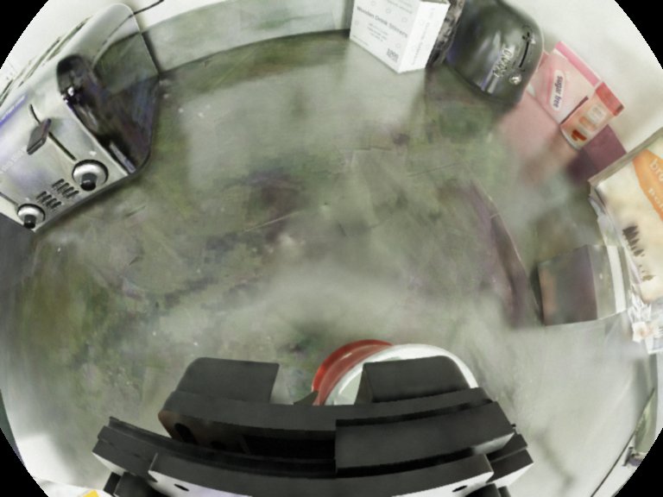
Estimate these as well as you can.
Query: Say the depth of the surface at (529,389). Report lengths in centimeters. A rough figure will do. Just the number.
Result: 22
Query: The small dark box @ (566,300) is how far from the camera? Report lengths in centimeters. A rough figure will do. Just the number.
Result: 21
Query: What depth does the camera see the silver toaster @ (91,142) at? Report lengths in centimeters. A rough figure will do. Just the number.
Result: 18
Query: Relative to the camera, is the pink box @ (559,83) nearer than the surface at (337,344)? (Y/N)
Result: N
Query: farther from camera: the surface at (211,317) or the surface at (282,25)?
Result: surface at (282,25)
